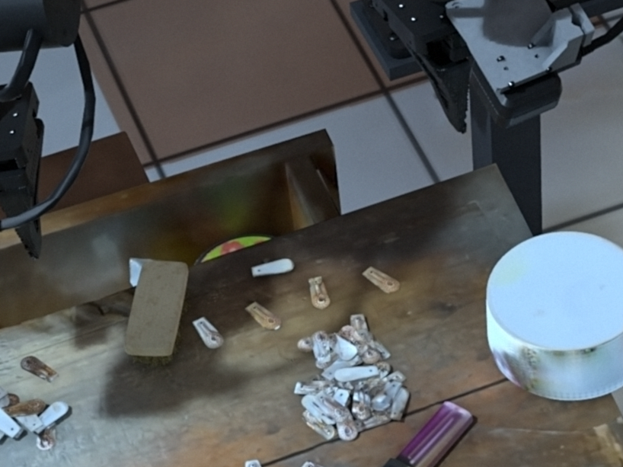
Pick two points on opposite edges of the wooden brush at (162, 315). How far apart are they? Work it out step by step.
True size ≈ 3.2 cm
Edge pixels: (131, 308), (180, 319)
Size in pixels = √((180 − 131)² + (319 − 308)²) = 50 px
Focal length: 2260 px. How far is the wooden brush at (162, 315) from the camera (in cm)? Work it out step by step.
Distance = focal length × true size ÷ size in pixels = 2260 × 3.2 ÷ 50 = 144.6 cm
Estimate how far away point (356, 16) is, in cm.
165.8
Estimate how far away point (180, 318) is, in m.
1.47
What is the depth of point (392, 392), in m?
1.42
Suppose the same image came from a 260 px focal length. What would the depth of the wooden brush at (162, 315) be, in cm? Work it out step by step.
Distance = focal length × true size ÷ size in pixels = 260 × 3.2 ÷ 50 = 16.6 cm
